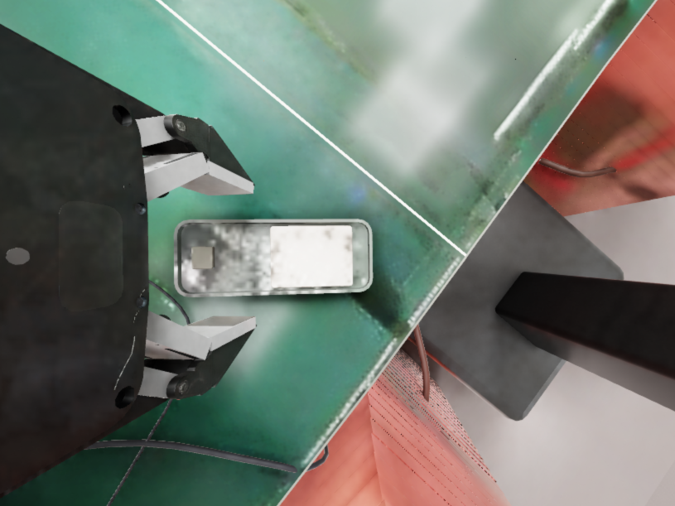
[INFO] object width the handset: 0.047 metres
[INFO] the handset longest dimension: 0.122 metres
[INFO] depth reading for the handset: 0.165 metres
